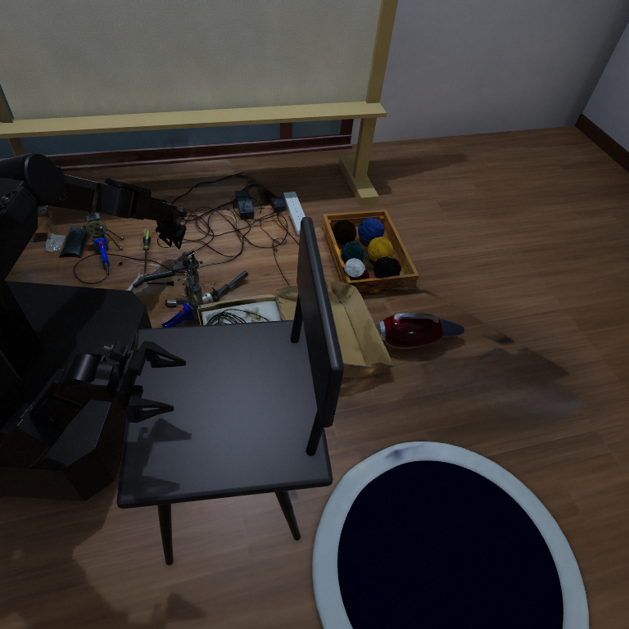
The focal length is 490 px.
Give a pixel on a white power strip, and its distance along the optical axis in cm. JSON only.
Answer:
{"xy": [291, 201], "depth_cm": 233.5}

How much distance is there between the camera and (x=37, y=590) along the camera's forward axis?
4.098ft

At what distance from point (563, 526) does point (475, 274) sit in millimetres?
1053

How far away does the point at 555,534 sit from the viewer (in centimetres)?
142.0

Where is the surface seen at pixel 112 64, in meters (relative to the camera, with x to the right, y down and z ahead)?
(-0.740, -0.917, 1.807)

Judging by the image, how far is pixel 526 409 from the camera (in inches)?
67.43

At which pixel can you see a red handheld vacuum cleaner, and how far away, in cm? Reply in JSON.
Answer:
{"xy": [422, 333], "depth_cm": 175.3}

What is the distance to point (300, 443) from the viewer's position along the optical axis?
1.06m

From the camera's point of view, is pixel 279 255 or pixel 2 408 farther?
pixel 279 255

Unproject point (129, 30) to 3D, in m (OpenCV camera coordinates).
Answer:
(-0.652, -1.002, 1.741)

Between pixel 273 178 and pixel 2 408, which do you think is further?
pixel 273 178

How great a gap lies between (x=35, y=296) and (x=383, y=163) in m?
1.84

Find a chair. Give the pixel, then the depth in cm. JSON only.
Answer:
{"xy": [283, 377], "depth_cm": 116.4}

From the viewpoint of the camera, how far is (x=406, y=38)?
2.40 metres

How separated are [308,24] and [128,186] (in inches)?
38.31

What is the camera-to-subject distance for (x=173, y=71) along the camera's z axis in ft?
6.17

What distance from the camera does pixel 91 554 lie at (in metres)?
1.31

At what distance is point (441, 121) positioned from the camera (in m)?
2.82

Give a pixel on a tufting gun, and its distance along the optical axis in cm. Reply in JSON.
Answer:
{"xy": [93, 223], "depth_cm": 197.4}

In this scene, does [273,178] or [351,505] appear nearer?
[351,505]

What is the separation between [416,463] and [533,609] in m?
0.47
